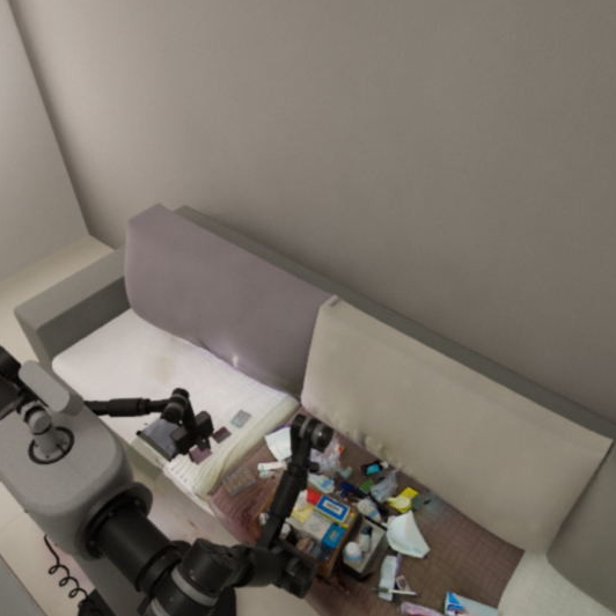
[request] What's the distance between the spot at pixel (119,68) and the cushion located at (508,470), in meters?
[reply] 2.22
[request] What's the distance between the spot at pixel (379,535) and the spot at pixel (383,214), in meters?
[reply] 1.05
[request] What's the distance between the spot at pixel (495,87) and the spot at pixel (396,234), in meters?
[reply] 0.58
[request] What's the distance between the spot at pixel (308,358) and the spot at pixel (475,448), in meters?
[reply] 0.64
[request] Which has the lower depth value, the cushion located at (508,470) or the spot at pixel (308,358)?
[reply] cushion located at (508,470)
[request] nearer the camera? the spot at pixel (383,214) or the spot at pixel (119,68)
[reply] spot at pixel (383,214)
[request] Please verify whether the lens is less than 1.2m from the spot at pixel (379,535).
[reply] No.
